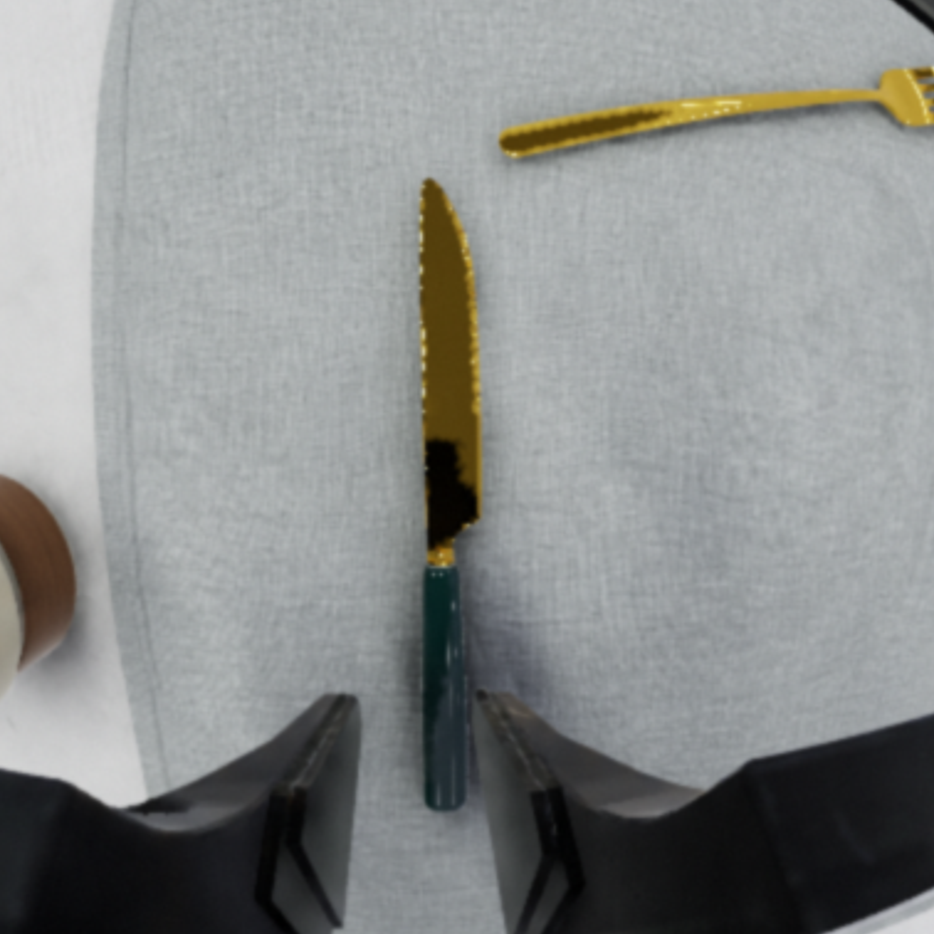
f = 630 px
Prompt: How far to the left or right of where the gripper is pointing is the gold fork at (x=905, y=87)?
(1) 0.184 m to the left (2) 0.184 m to the right
Response: (2)

Prompt: Which way is the green-handled gold knife at (x=455, y=347), left or right of the gripper jaws?
(1) left (2) right
Response: (2)

Prompt: how far forward along the approach axis is the green-handled gold knife at (x=455, y=347) relative to the finger tips
(1) 0.766 m (2) 0.076 m (3) 0.164 m (4) 0.354 m
Response: (2)

